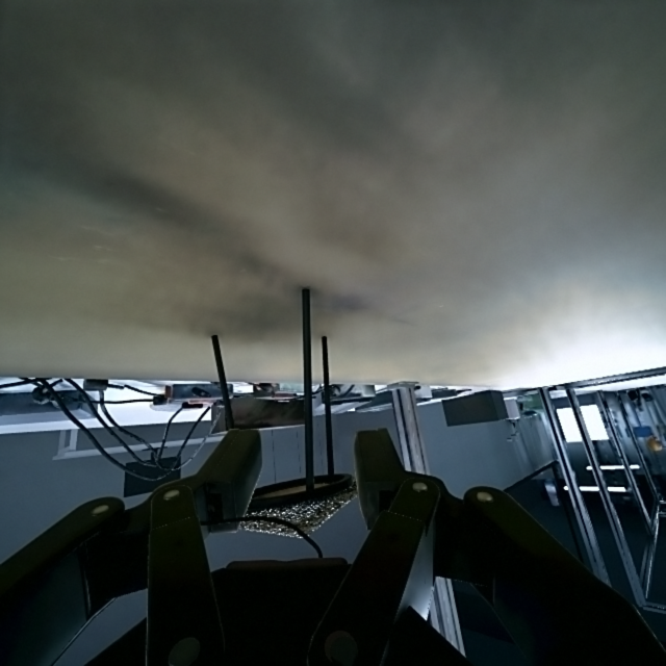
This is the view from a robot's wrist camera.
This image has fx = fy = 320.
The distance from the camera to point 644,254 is 23.2 centimeters.
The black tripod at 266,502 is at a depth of 19.6 centimeters.
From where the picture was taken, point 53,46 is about 7.6 centimeters away.
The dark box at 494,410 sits 147.1 centimeters from the camera.
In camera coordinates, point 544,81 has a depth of 9.9 centimeters.
